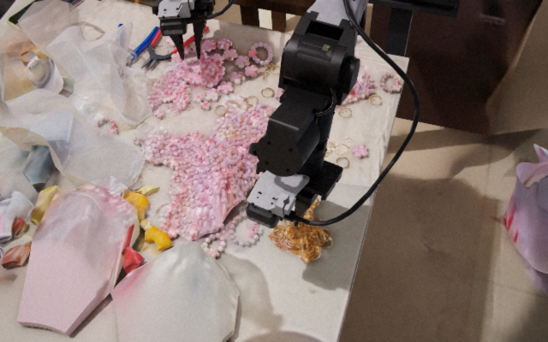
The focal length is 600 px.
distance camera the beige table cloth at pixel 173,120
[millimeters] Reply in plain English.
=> The beige table cloth at pixel 173,120 sits about 1033 millimetres away.
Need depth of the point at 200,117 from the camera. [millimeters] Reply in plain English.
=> Maybe 1034 millimetres.
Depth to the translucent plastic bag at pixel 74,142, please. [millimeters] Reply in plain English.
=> The translucent plastic bag at pixel 74,142 sits about 970 millimetres away.
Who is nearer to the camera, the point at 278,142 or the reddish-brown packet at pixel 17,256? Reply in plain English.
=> The point at 278,142, it seems.
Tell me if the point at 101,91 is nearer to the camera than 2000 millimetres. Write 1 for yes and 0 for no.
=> 1
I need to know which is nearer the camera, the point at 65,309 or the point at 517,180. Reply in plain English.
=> The point at 65,309, by the look of it.
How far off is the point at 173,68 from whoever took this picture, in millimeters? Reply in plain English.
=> 1091 millimetres.
